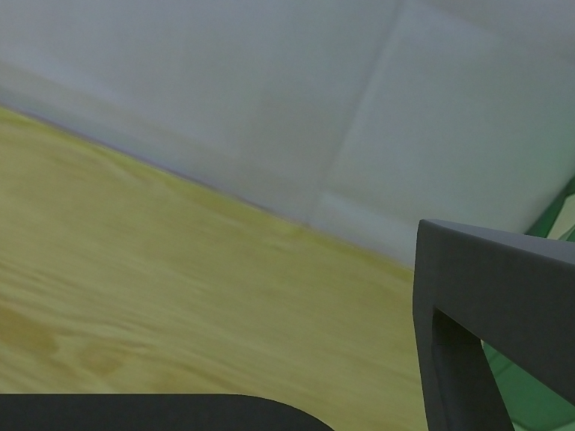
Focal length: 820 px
What's the depth of point [423, 290] in this frame in m? Leave out the unit.
0.11

Which of these two is further from the camera: point [47, 173], point [433, 402]?
point [47, 173]

Does point [485, 397] sit beyond the 0.07 meters mark from the camera? Reply YES or NO.
YES.

From the camera, how far is point [221, 387] in m? Leave out the unit.
0.58

